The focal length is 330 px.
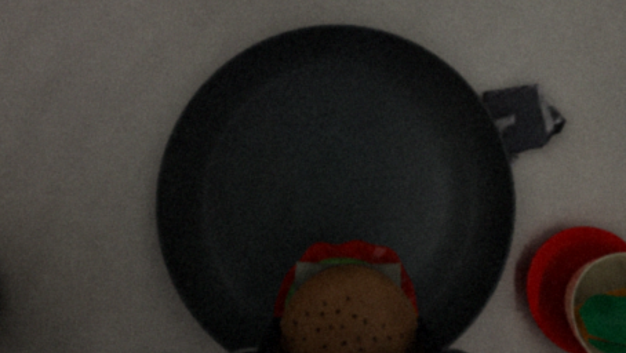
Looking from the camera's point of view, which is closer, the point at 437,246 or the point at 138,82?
the point at 437,246

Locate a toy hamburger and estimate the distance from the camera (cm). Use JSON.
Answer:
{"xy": [341, 335], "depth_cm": 14.1}

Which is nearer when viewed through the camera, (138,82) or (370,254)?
(370,254)

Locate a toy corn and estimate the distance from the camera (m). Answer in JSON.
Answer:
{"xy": [614, 316], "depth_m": 0.206}

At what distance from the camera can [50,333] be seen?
278 mm

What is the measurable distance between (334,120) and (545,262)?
0.197m

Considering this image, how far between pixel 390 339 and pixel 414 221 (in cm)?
12.7

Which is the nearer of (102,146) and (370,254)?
(370,254)

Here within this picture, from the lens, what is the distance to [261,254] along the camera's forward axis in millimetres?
262

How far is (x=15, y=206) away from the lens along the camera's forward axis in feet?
0.931

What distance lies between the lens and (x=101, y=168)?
28.0cm

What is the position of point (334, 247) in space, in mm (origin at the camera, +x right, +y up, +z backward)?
(15, -39, -188)

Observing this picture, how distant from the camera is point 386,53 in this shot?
244 millimetres

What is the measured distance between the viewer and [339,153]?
0.854 ft

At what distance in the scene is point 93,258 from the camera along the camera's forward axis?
27.8 centimetres

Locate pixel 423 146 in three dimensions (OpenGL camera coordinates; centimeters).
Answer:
(9.2, 2.5, -25.6)

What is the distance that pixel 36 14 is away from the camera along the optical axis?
0.948ft

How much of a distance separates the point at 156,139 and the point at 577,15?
1.218ft

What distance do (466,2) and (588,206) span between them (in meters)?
0.198
